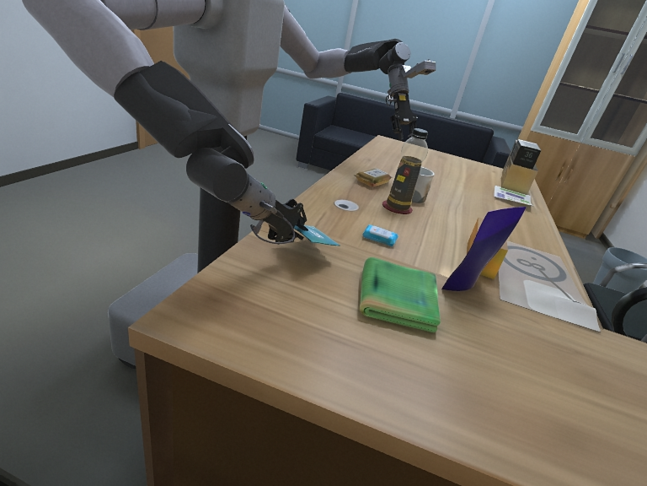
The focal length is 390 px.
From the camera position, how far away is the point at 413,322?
68.0cm

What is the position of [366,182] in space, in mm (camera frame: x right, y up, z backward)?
(143, 199, -1281)

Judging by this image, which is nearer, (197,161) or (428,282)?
(197,161)

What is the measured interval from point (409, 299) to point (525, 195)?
3.455 ft

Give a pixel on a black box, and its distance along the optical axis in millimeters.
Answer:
[529,150], 1455 millimeters

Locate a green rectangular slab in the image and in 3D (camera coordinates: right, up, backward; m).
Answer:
(389, 302), at (0.118, -0.106, -0.690)

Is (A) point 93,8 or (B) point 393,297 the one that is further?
(B) point 393,297

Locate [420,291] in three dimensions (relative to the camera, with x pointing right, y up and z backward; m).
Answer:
(0.186, -0.093, -0.744)

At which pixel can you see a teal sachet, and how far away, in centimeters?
(318,235), 80.8 centimeters

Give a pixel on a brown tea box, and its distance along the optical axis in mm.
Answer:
(521, 174), 1494 mm

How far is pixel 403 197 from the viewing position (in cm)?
111.4

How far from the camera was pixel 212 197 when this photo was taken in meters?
1.17

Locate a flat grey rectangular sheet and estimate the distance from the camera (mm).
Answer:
(536,278), 928 mm

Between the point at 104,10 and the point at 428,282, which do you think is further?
the point at 428,282

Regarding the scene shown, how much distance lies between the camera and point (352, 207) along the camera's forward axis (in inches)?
43.43

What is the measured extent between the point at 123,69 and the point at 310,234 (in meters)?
0.41

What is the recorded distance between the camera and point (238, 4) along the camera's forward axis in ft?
2.84

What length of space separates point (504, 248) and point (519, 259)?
0.18m

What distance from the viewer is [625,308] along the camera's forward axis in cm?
139.4

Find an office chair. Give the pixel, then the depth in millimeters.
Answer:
(616, 313), 1414 millimeters

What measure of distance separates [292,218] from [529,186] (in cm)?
116.0

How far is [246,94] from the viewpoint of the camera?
3.380 feet

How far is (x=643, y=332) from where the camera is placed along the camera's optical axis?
1595 mm
